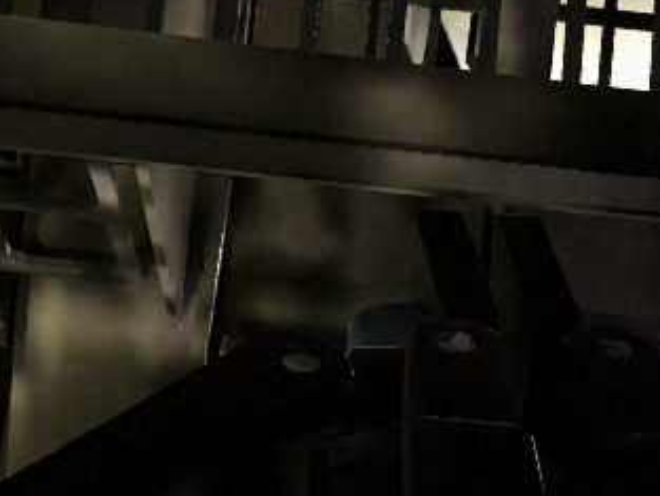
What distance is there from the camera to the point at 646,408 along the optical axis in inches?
4.60

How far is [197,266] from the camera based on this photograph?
0.624 feet

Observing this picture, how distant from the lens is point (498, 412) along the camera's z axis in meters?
0.114

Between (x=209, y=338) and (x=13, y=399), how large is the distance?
0.037 meters

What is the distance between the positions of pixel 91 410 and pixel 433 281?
77mm

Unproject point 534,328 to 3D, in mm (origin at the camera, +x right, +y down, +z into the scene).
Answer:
(25, 10, 137)

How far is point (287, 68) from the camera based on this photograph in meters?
0.129

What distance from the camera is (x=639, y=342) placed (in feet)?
0.424

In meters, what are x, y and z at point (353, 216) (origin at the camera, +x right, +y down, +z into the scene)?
(0.004, -0.006, 0.200)

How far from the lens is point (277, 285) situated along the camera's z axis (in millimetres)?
199

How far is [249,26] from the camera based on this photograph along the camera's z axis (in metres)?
0.201

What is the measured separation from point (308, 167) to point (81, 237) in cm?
7.4

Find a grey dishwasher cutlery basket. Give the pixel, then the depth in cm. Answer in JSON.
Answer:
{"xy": [230, 159], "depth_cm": 12.8}

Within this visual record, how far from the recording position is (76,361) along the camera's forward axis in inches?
7.56

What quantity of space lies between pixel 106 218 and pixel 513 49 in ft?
0.218
